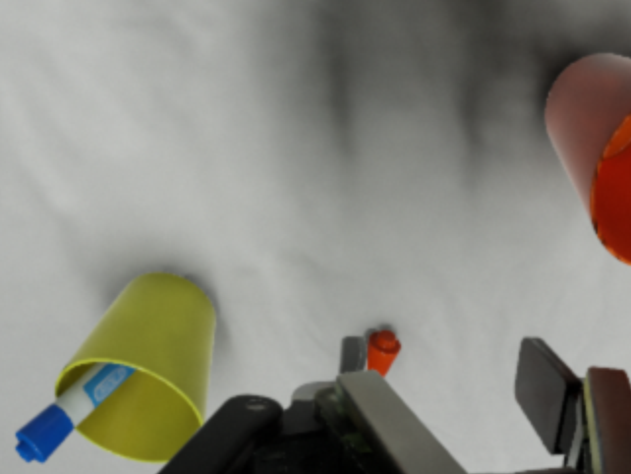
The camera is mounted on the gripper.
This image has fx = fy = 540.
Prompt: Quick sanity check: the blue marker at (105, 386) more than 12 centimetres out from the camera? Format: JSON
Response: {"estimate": true}

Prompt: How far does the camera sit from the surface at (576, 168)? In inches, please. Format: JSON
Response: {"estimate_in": 7.3}

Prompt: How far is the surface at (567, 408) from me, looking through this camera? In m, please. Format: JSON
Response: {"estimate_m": 0.126}

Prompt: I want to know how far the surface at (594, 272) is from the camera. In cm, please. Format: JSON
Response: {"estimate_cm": 28.4}

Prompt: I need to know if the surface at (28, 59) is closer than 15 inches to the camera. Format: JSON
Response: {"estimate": true}

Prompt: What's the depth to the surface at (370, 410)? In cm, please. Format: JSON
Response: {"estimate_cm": 10.1}

